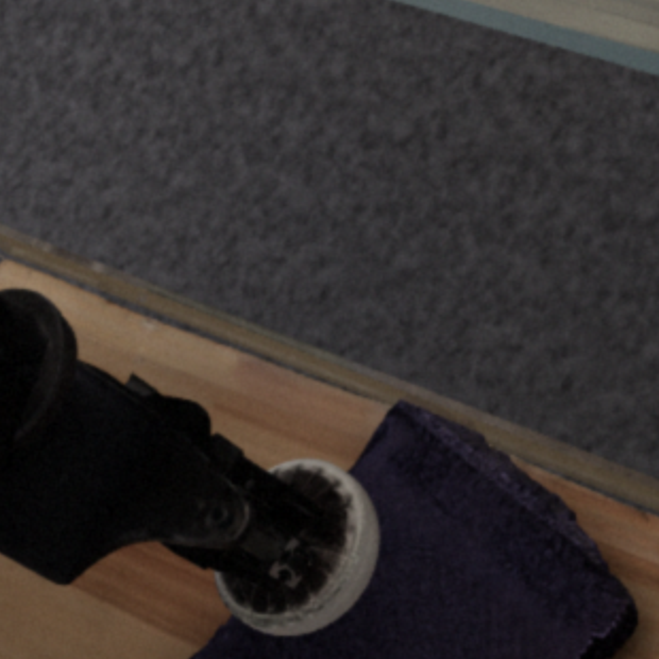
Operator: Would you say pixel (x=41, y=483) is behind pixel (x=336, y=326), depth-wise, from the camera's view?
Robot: no
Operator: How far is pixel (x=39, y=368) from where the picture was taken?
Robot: In camera coordinates, pixel (x=39, y=368) has a depth of 0.89 m.
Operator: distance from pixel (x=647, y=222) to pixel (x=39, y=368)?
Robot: The straight-line distance between pixel (x=647, y=222) and pixel (x=39, y=368) is 0.96 m.
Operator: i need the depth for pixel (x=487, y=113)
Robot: From the viewpoint of this photo, pixel (x=487, y=113) is 1.91 m away.
